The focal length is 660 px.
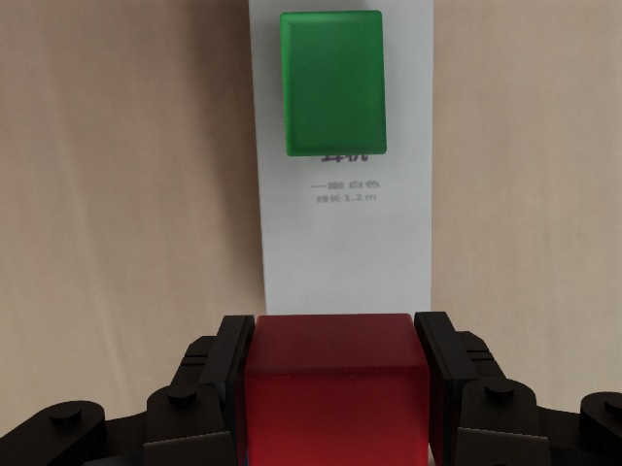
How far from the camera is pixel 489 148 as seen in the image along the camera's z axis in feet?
1.108

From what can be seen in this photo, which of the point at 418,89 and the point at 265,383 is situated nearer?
the point at 265,383

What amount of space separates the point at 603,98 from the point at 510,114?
46mm

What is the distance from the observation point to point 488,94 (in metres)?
0.330

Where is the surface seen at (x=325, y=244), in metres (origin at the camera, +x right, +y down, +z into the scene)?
(0.005, 0.004, 0.232)

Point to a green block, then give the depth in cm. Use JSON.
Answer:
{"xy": [346, 95], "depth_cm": 18.1}

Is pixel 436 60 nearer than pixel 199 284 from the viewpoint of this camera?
Yes

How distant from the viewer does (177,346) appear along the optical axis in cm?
36.9

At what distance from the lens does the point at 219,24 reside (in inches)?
12.70

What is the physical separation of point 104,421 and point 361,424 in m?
0.054

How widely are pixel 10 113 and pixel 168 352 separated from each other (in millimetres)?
151

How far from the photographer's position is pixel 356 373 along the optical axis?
0.135 meters

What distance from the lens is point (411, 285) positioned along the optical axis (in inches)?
9.22

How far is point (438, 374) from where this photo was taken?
12.7 cm

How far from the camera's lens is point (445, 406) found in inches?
4.81

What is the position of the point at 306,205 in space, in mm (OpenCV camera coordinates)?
(-2, -10, 229)

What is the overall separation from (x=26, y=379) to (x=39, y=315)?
4.1 cm

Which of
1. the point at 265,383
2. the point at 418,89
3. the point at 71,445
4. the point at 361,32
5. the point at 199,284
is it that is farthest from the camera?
the point at 199,284
